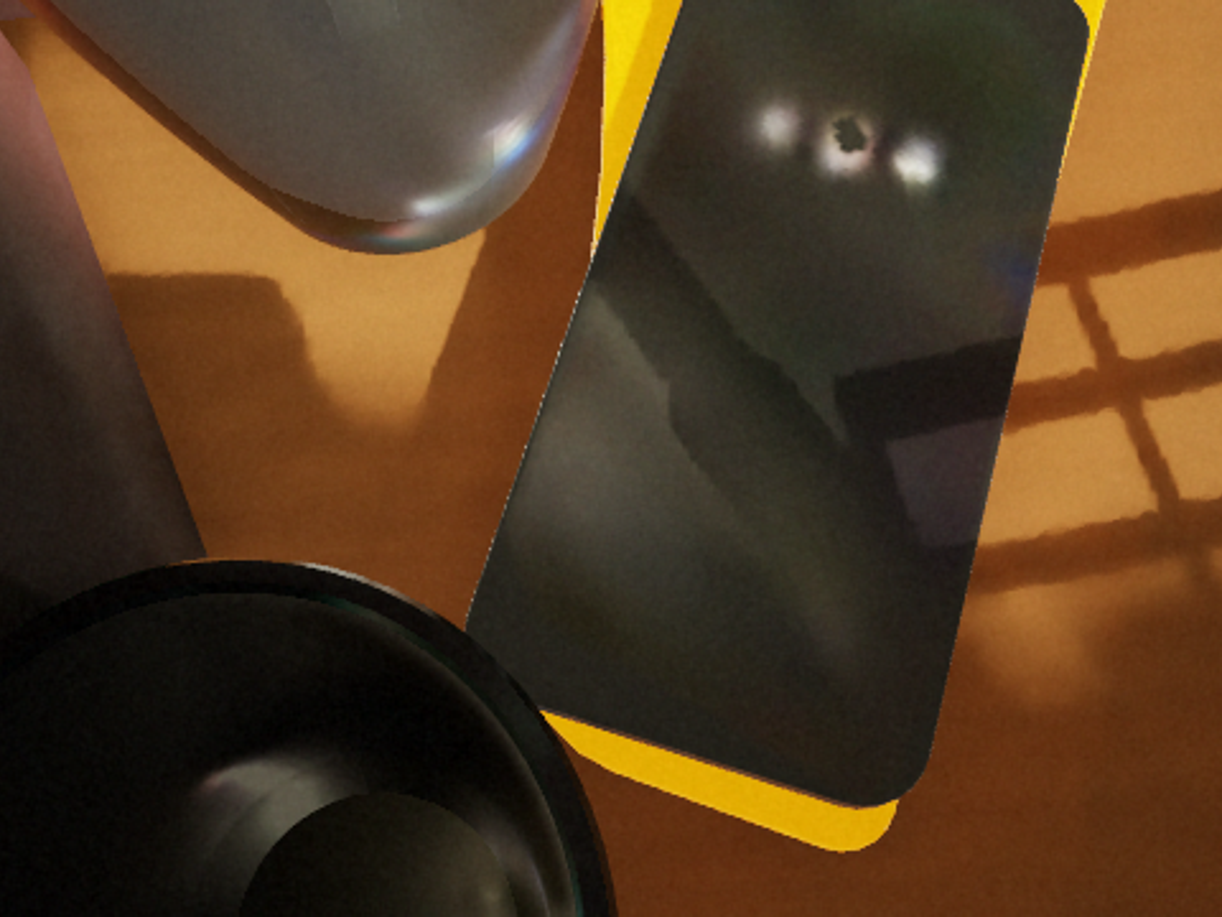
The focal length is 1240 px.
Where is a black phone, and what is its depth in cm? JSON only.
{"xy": [772, 225], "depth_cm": 20.6}
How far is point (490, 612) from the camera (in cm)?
18.7
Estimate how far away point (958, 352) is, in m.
0.20
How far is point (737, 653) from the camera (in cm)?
18.2
